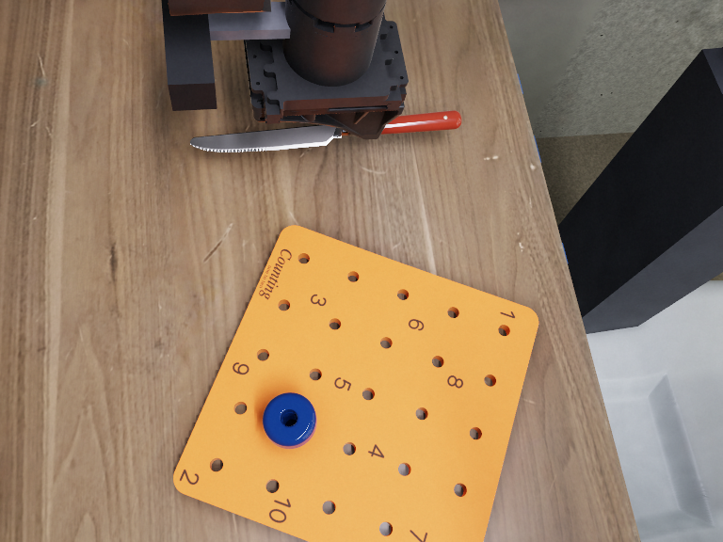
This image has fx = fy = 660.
Where along the depth axis is the blue peg toy at (x=279, y=420), counting from the camera, in cm? A rough figure will do.
Answer:
Roughly 41 cm.
What's the camera's distance to the spot at pixel (x=697, y=393), in cm? A rough figure will do.
Answer:
102 cm, roughly.
Find the distance between the knife at (x=293, y=137) and the camera. Report lengths in cm. A rough figure will do.
Answer:
That's 51 cm.
How long would a straight line from the knife at (x=293, y=137) to the orange pegboard at (x=235, y=437) be, in cm? A rough figure will do.
Answer:
Roughly 23 cm.
I need to know which of the spot at pixel (x=502, y=76) and the orange pegboard at (x=235, y=437) is farther from the camera.
Answer:
The farther one is the spot at pixel (x=502, y=76).
Distance, the spot at pixel (x=19, y=98) to the blue peg toy at (x=279, y=420), in cm? A rough figure will do.
Answer:
Approximately 35 cm.
How far is the spot at pixel (x=197, y=158) to the spot at pixel (x=124, y=243), in cm? A rough figure will do.
Answer:
Straight line: 9 cm.
depth of the spot at pixel (x=17, y=388)
Report lengths in cm. A rough figure will do.
Answer:
Its depth is about 45 cm.
